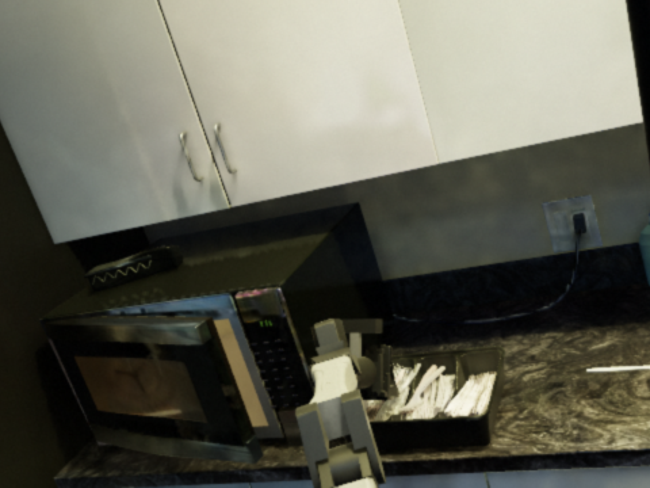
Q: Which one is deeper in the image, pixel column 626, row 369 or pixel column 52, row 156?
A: pixel column 52, row 156
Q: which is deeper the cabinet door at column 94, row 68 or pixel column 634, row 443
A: cabinet door at column 94, row 68
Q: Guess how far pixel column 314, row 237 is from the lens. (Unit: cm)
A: 153
